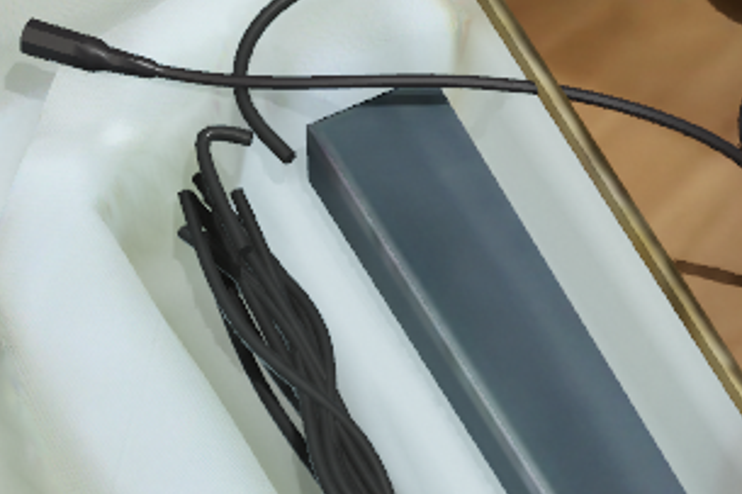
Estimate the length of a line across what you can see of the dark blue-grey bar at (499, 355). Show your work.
True size: about 4.2 cm
Edge pixels: (442, 391), (576, 310)
Size in pixels = sqrt((576 - 442)^2 + (391 - 310)^2) = 157 px
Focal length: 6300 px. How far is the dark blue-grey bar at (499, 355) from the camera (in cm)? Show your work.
Depth = focal length * true size / size in pixels = 6300 * 4.2 / 157 = 168.5 cm
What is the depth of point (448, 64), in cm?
168.9
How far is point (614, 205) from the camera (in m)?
1.637
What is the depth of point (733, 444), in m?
1.597
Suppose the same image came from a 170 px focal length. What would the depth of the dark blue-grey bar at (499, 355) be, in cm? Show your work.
Depth = focal length * true size / size in pixels = 170 * 4.2 / 157 = 4.5 cm
